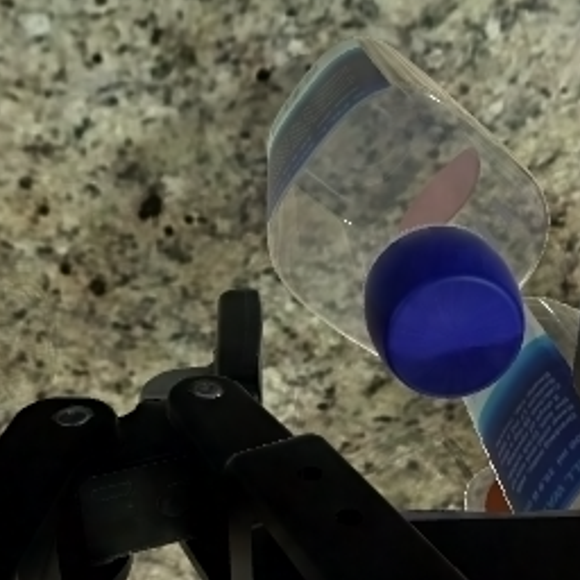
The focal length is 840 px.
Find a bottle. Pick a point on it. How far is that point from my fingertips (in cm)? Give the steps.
Where the fingertips would meet: at (414, 324), depth ≈ 17.2 cm
Bottle: at (365, 166), depth ≈ 18.5 cm
Forward = object depth − fingertip depth = 18.5 − 17.2 = 1.3 cm
Right of the fingertips ≈ -0.9 cm
Down from the fingertips ≈ -3.5 cm
Distance = √(forward² + right² + down²) = √(1.3² + (-0.9)² + (-3.5)²) = 3.8 cm
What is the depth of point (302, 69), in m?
0.311
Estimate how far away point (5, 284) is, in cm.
34.4
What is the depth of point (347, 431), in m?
0.384
